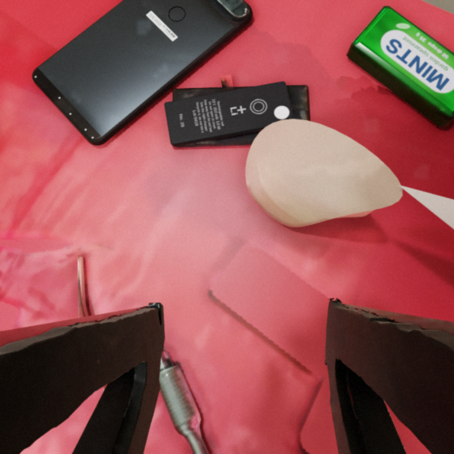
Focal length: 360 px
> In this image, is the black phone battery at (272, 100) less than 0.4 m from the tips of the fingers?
Yes
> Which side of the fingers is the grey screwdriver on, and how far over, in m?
Left by 0.050 m
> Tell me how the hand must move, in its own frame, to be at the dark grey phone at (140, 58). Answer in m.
Left by 0.082 m, up by 0.092 m, forward by 0.212 m
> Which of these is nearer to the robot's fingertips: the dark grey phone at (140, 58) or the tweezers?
The tweezers
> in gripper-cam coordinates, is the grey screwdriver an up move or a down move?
Down
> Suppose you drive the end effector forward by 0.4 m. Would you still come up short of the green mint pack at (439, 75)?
No
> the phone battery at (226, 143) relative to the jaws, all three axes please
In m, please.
Left by 0.020 m, up by 0.033 m, forward by 0.193 m
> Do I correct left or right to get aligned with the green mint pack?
Right
